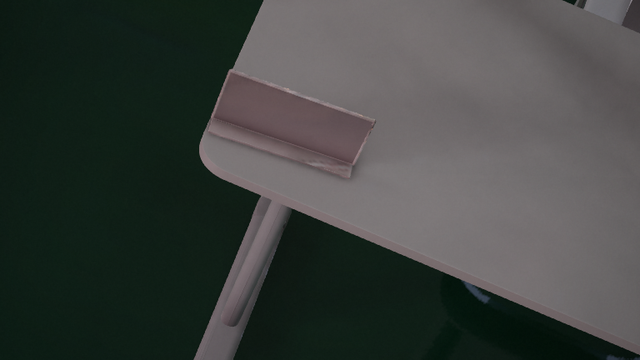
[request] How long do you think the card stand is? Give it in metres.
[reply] 0.21 m
